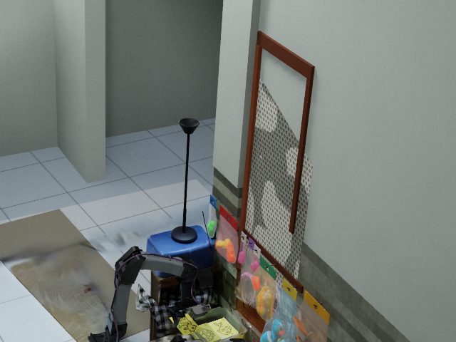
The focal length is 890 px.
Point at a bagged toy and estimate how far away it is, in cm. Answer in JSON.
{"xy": [309, 325], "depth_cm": 316.2}
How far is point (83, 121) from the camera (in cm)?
505.3
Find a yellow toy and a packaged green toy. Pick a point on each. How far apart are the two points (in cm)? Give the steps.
Yellow toy: pixel (261, 285), depth: about 338.5 cm
Packaged green toy: pixel (211, 224), depth: about 366.4 cm
Offset across the image: about 28.9 cm
Depth offset = 366.4 - 338.5 = 27.9 cm
Total distance = sqrt(offset across the image^2 + depth offset^2) = sqrt(28.9^2 + 27.9^2) = 40.2 cm
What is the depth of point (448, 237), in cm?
248.6
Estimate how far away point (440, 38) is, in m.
2.365
